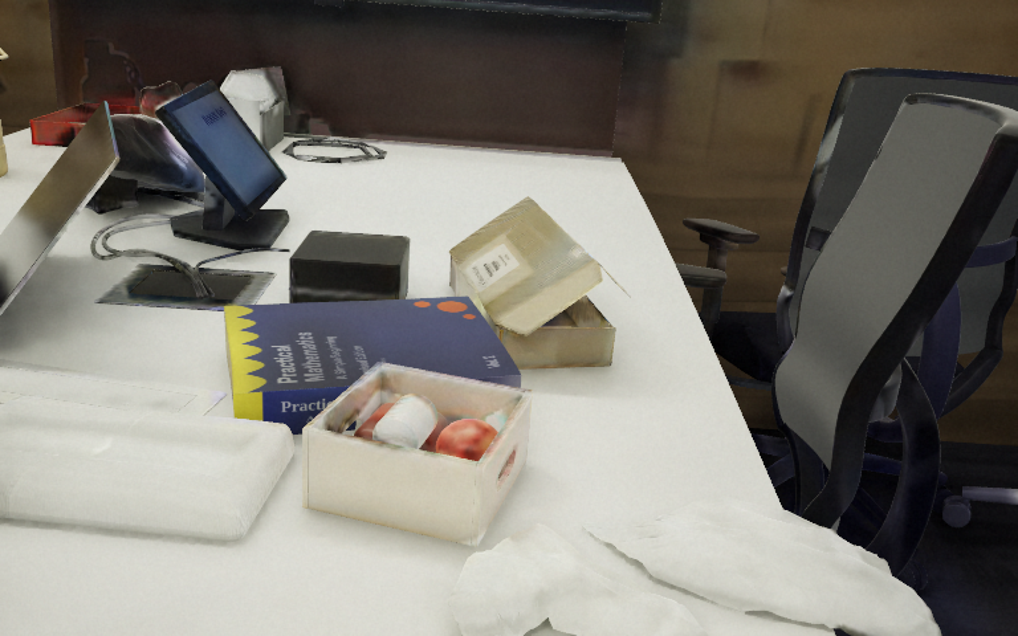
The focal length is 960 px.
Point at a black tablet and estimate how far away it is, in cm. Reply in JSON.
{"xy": [241, 184], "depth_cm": 120.9}
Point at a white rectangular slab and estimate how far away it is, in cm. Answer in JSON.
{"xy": [102, 457], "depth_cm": 68.7}
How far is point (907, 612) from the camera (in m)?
0.587
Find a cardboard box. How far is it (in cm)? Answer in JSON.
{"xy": [548, 285], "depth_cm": 92.5}
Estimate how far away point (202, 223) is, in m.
1.308
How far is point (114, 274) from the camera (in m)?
1.112
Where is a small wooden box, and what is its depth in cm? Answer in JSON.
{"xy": [355, 464], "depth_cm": 65.0}
